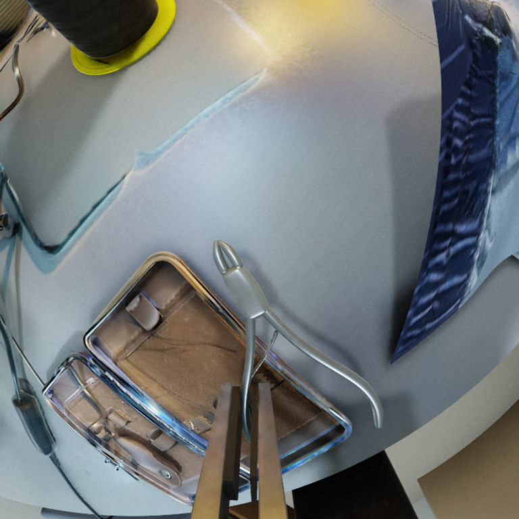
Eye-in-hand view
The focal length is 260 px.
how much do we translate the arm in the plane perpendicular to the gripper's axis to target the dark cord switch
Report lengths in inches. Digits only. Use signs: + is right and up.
(-7.3, -2.7)

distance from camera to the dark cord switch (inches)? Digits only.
5.2

